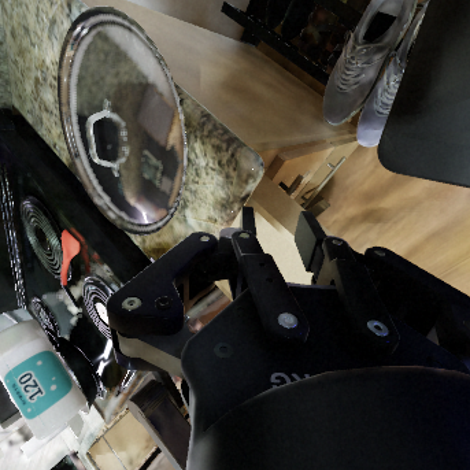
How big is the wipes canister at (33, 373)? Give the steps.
Real size ≈ 27.2 cm
Edges: (4, 328), (64, 423)
Size in the image = sqrt((64 - 4)^2 + (423 - 328)^2) = 112 px
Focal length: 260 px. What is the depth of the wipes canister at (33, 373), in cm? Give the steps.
Distance from the camera = focal length * real size / size in the image = 260 * 27.2 / 112 = 63.1 cm
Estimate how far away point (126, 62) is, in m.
0.344
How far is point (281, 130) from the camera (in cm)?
49.6
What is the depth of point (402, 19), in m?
0.534
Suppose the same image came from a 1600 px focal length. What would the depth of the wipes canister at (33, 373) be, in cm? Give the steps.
Distance from the camera = focal length * real size / size in the image = 1600 * 27.2 / 112 = 388.6 cm
